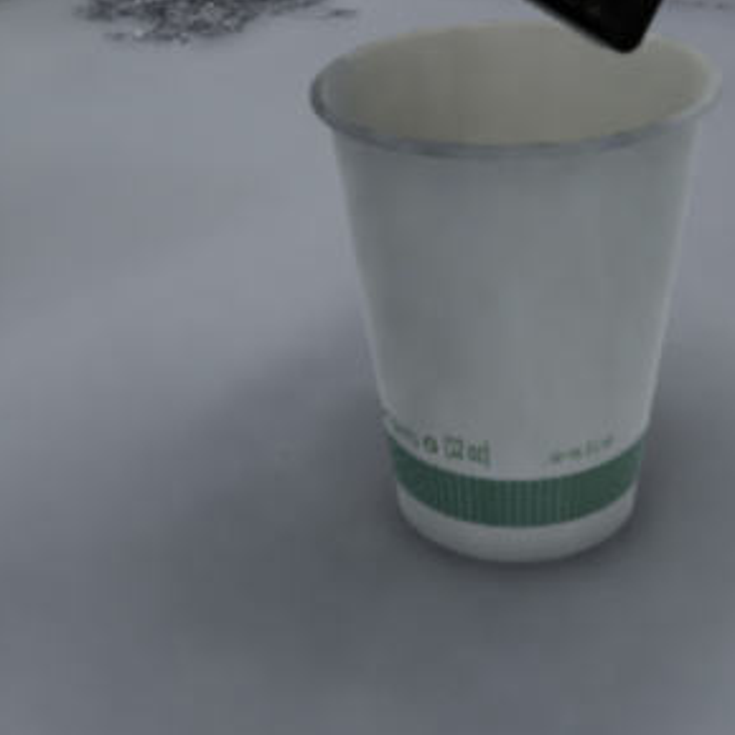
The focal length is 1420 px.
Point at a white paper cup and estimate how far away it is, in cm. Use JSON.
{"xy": [502, 240], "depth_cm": 28.2}
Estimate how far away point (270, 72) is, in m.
0.669
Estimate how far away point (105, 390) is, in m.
0.408
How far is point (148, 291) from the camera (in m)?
0.465
